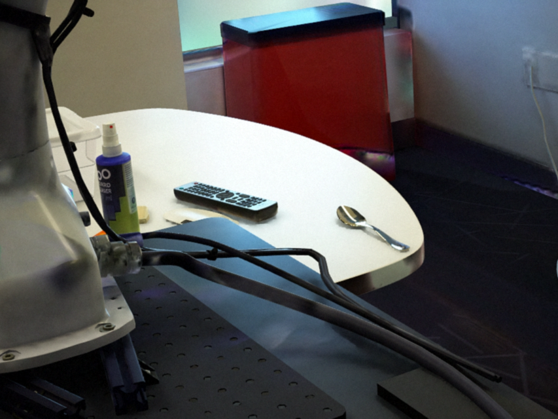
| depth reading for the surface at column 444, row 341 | 2.92 meters. |
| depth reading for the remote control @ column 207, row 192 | 1.79 meters. |
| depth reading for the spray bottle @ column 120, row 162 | 1.58 meters. |
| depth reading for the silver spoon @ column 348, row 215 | 1.68 meters. |
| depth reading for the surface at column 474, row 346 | 2.88 meters. |
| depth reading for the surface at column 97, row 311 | 0.91 meters. |
